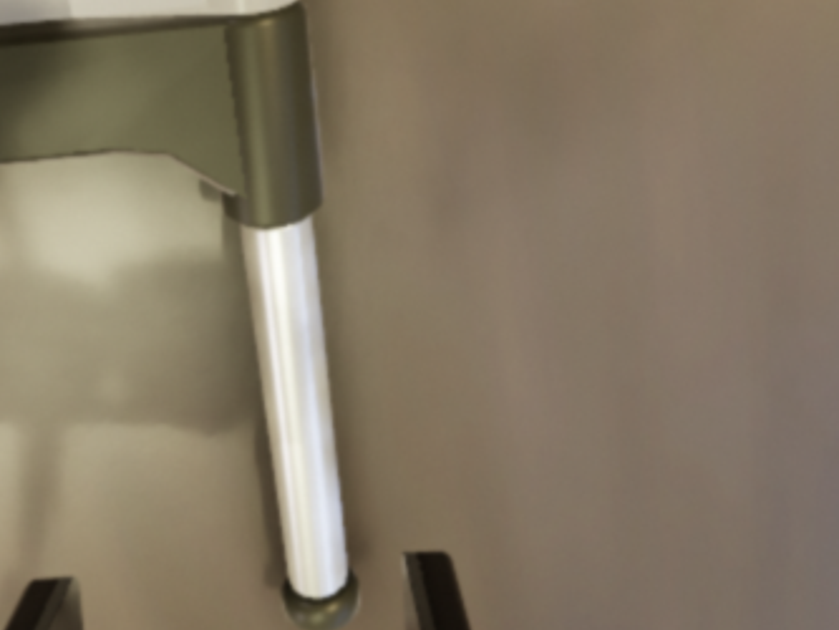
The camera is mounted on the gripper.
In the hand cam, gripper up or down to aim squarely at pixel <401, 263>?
up
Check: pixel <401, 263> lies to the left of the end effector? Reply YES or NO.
NO
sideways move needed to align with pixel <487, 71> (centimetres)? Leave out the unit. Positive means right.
+4.4
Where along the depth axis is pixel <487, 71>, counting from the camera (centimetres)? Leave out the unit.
19.6
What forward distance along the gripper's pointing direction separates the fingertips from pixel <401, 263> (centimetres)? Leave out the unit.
6.0
